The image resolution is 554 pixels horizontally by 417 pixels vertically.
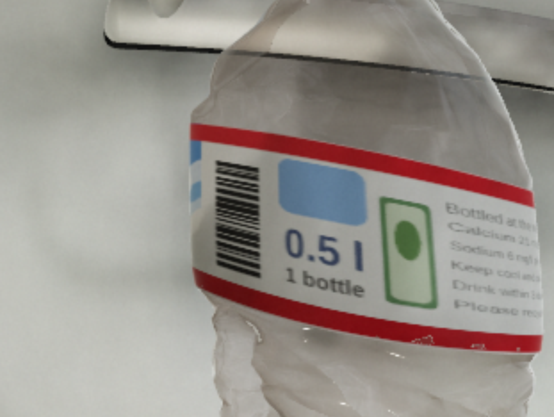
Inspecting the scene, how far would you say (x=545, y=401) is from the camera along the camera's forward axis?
0.432 ft

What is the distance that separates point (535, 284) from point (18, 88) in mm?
183

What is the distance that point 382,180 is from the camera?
0.316 feet

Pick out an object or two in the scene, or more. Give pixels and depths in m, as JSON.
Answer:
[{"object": "crushed water bottle", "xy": [399, 237], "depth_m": 0.094}]

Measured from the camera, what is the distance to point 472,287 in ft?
0.305

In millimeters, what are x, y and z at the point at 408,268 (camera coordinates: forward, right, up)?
(93, 25, -11)

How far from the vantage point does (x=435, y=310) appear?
0.300 feet

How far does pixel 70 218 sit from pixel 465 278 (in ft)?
0.430

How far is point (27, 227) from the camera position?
0.561 ft

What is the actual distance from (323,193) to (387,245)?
0.052ft

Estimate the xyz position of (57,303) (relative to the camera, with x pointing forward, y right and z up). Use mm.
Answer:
(167, -78, -33)

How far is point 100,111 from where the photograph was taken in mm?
166

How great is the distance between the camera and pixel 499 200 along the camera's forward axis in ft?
0.321

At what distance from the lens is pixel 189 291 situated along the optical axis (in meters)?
0.156
